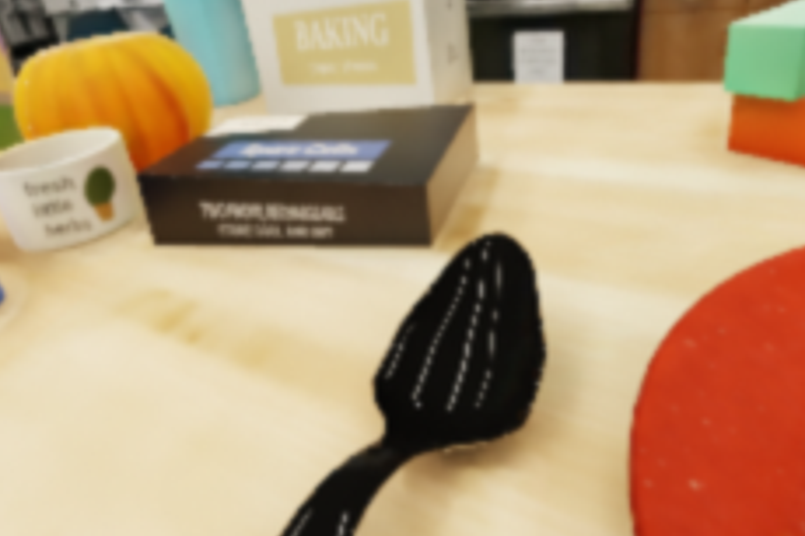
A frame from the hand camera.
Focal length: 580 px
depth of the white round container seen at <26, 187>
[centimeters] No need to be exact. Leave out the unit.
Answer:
34
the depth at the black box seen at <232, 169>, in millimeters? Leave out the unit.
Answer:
313
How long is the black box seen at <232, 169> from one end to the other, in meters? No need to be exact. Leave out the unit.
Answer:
0.19
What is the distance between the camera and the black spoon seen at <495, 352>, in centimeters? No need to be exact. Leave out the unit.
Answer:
19
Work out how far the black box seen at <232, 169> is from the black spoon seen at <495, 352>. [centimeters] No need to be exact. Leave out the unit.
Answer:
18
